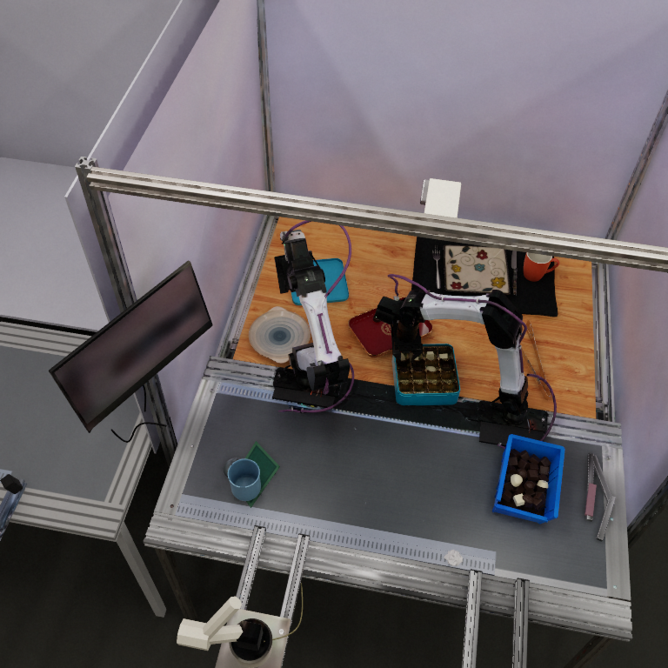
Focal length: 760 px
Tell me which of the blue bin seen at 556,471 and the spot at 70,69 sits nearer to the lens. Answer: the blue bin seen at 556,471
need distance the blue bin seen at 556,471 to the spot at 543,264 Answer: 2.4 feet
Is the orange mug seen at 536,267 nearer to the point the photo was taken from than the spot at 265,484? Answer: no
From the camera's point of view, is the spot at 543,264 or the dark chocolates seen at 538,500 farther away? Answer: the spot at 543,264
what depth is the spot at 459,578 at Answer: 6.3 feet
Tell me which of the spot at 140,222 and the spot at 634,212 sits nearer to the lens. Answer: the spot at 140,222
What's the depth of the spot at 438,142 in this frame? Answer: 8.1 feet
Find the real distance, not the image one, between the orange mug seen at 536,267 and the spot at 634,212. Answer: 1.2 feet
